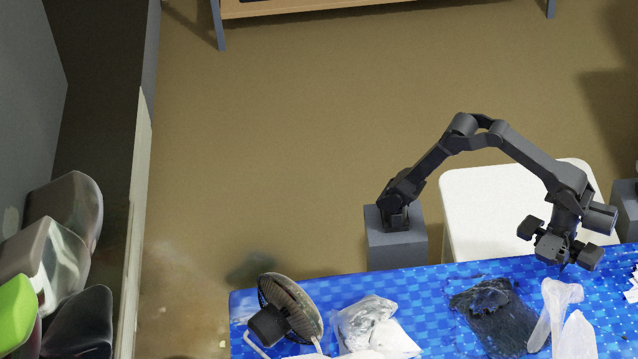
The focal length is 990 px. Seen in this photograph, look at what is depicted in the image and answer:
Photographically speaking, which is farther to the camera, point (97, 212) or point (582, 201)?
point (97, 212)

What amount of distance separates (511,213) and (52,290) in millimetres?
1135

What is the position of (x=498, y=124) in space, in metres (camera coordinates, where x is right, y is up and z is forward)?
(0.369, 0.112, 2.024)

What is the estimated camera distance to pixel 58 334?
94.42 inches

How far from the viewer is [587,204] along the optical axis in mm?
2037

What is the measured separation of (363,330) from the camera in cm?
211.8

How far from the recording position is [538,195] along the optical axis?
2449mm

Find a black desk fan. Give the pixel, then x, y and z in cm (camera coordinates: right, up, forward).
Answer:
(264,327), at (-11.2, -30.4, 202.8)

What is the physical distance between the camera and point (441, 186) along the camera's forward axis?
2.496m

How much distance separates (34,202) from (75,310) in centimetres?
35.2

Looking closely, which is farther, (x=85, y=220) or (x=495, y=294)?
(x=85, y=220)

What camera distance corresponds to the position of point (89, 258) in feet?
8.550

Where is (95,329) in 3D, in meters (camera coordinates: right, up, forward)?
(-0.545, -0.365, 2.404)

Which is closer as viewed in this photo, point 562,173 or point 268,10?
point 562,173

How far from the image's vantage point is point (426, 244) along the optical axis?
2.340m

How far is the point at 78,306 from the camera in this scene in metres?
2.439

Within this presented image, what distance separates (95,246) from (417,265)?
91.8 centimetres

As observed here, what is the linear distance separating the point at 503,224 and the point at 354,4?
1.433 meters
